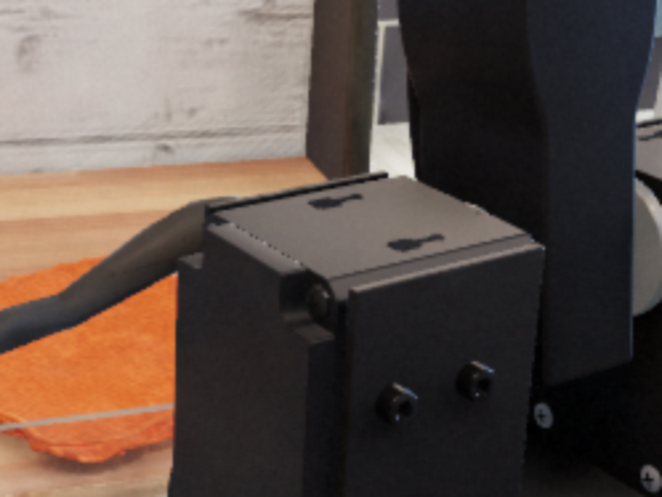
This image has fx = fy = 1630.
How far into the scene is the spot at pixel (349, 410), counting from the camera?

about 7.3 inches

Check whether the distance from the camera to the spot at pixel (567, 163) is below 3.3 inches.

nope

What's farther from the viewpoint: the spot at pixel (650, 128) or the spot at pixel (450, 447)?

the spot at pixel (650, 128)

